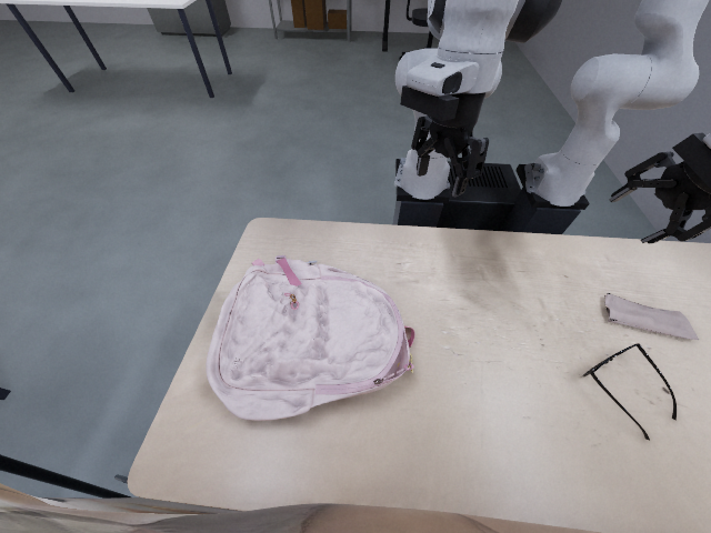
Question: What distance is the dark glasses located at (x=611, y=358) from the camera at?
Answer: 619 mm

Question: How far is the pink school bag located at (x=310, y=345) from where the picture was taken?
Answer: 619 mm

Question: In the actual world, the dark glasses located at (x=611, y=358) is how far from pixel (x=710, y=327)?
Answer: 338 mm

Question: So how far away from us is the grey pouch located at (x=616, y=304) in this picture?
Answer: 734 mm

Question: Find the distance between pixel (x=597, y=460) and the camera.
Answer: 548 mm

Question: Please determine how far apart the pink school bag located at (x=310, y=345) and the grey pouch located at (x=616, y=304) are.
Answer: 759 mm

